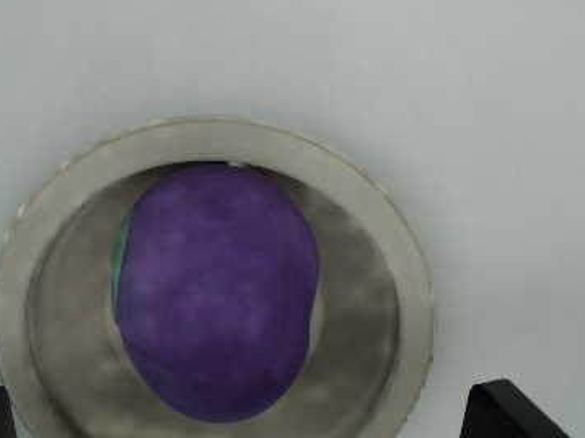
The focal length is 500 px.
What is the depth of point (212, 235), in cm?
12.7
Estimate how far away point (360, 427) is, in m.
0.16
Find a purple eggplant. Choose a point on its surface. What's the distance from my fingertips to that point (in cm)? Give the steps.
Where the fingertips would meet: at (243, 410), depth ≈ 9.1 cm
Purple eggplant: at (196, 253), depth ≈ 12.6 cm
Ahead = object depth - fingertip depth = 12.6 - 9.1 = 3.5 cm
Right of the fingertips ≈ -1.1 cm
Down from the fingertips ≈ -2.5 cm
Total distance = √(ahead² + right² + down²) = √(3.5² + (-1.1)² + (-2.5)²) = 4.4 cm
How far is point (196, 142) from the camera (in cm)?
15.3
